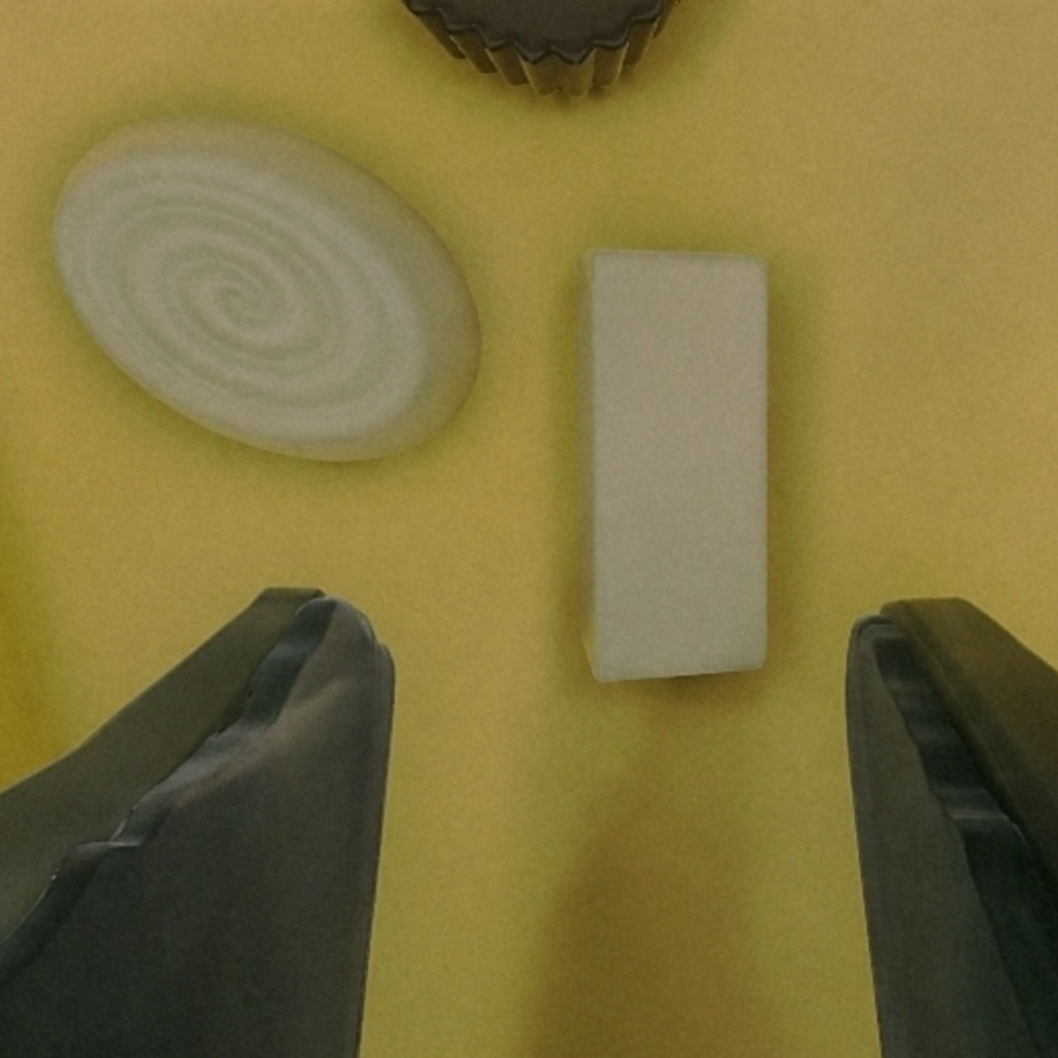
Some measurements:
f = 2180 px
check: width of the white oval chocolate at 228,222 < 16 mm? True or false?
False.
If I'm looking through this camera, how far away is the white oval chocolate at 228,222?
184 mm.
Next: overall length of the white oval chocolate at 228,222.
39 mm.
